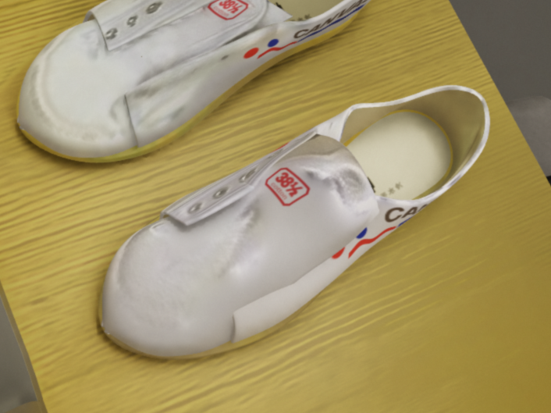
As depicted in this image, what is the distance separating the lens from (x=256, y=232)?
34.3 cm

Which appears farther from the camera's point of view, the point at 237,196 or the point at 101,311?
the point at 101,311

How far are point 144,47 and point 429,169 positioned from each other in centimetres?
19.9

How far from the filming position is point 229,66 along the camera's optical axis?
1.200 feet

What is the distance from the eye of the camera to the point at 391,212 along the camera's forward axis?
1.217ft

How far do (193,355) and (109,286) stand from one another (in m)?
0.066

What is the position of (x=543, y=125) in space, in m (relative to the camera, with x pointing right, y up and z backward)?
(0.452, 0.138, -1.128)

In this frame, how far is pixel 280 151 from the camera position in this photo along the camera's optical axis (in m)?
0.352

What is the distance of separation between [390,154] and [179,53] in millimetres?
156

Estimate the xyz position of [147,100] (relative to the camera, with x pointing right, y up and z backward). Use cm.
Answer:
(-7.2, 6.0, -36.1)

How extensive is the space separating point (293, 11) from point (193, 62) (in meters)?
0.118

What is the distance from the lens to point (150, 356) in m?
0.372

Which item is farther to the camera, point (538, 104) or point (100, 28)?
point (538, 104)

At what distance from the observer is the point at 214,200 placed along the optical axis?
349mm

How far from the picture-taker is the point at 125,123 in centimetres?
36.9

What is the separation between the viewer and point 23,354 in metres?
0.248

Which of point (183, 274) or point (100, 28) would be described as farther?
point (100, 28)
